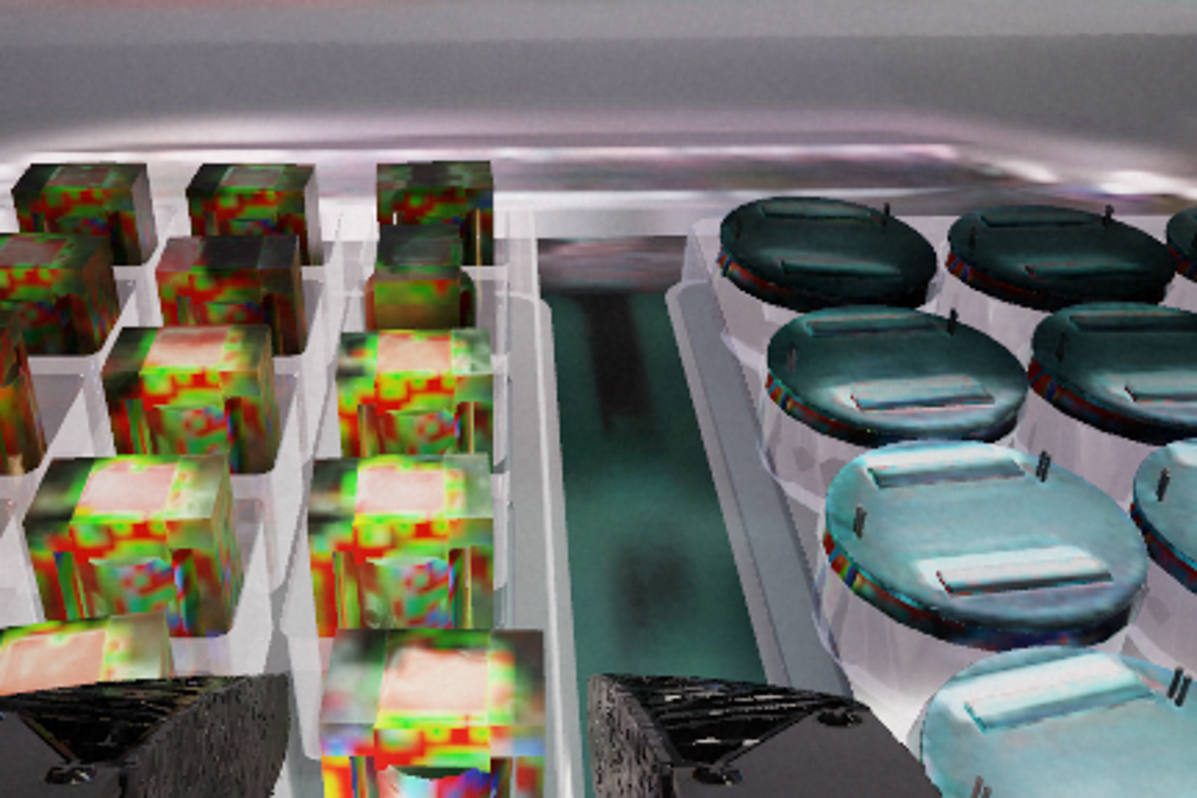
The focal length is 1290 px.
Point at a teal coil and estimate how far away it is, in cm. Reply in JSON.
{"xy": [943, 522], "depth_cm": 25.7}
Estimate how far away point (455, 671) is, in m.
0.188
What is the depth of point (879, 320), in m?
0.327
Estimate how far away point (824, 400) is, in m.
0.296
